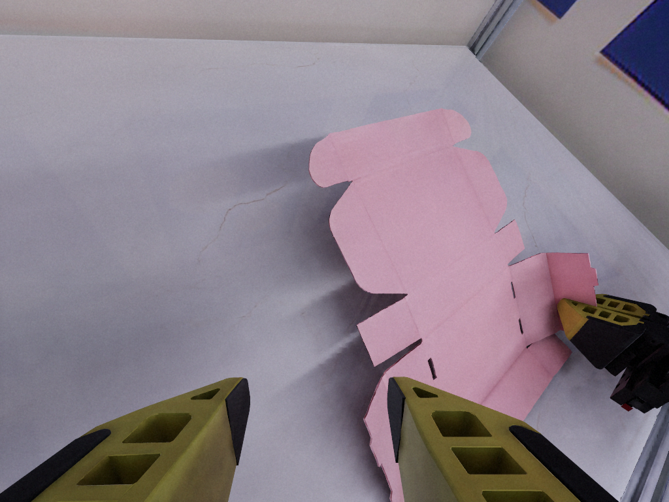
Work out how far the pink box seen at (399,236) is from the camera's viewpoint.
Roughly 24.0 cm from the viewpoint.
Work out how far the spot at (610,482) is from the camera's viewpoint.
Roughly 28.2 cm from the viewpoint.
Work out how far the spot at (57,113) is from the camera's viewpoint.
Roughly 28.7 cm from the viewpoint.
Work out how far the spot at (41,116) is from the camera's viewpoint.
Roughly 28.0 cm from the viewpoint.
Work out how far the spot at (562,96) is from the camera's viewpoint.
Roughly 65.0 cm from the viewpoint.
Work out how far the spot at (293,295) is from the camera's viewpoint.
Roughly 27.3 cm from the viewpoint.
